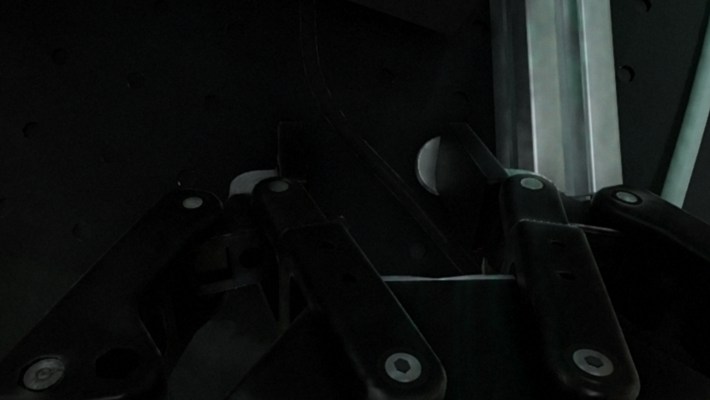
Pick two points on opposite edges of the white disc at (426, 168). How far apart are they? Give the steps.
True span ≈ 1.5 cm
Endpoints: (426, 189), (427, 141)
Span in pixels = √((427 - 426)² + (189 - 141)²) = 48 px
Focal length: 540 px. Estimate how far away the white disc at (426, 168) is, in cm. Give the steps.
Depth = focal length × true span / span in pixels = 540 × 1.5 / 48 = 16.9 cm
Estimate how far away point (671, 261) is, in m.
0.113
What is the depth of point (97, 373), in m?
0.075
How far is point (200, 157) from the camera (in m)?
0.170
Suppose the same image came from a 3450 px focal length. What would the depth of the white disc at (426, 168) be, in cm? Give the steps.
Depth = focal length × true span / span in pixels = 3450 × 1.5 / 48 = 107.8 cm
